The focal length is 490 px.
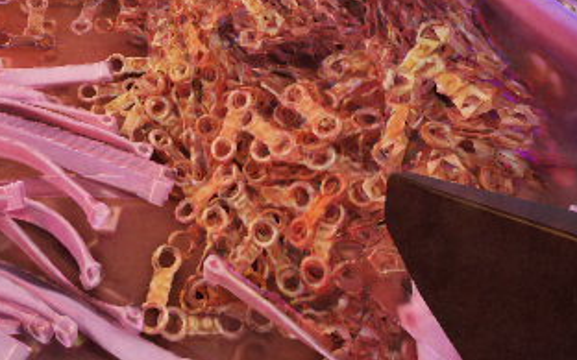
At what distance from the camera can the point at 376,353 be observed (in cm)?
35.2

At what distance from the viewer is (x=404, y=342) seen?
13.31 inches

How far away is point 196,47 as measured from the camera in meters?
0.384

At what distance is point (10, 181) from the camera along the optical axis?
0.322 metres

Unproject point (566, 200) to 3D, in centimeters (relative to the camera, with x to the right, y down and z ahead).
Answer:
(18.6, 0.6, 41.9)

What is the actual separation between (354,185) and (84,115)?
208 millimetres

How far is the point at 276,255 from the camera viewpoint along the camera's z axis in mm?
371

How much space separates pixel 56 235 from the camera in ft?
1.072

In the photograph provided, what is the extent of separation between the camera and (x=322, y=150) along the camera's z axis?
1.192 ft

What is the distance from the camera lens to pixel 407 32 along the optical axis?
1.189ft

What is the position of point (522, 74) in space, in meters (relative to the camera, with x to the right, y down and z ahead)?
(0.150, -0.076, 0.374)

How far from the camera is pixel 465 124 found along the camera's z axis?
331 millimetres

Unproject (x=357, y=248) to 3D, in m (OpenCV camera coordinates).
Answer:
(0.037, 0.039, 0.348)
